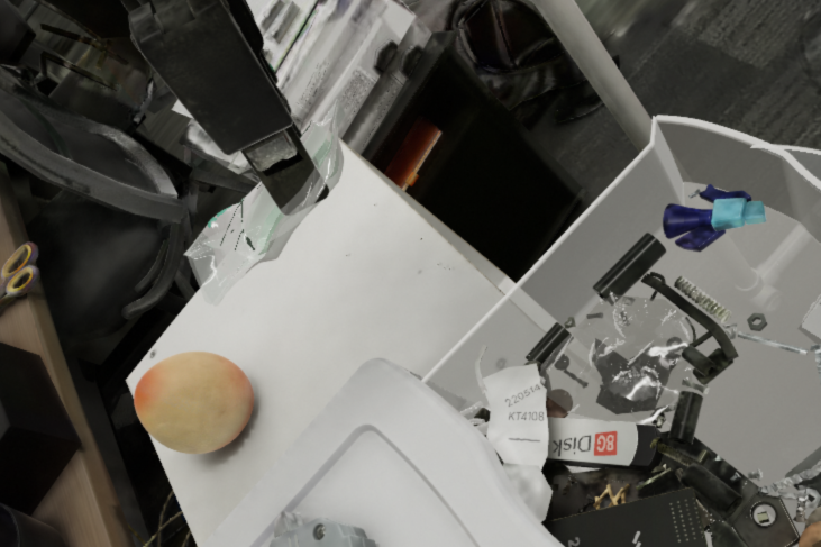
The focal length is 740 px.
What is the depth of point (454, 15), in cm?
149.7
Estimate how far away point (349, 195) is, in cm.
60.2
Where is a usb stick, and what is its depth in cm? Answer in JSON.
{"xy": [580, 449], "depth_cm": 28.1}
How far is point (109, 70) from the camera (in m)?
1.74
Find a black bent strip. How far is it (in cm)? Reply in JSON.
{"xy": [685, 303], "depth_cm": 28.8}
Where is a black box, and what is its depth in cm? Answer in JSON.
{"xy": [23, 443], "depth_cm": 77.8}
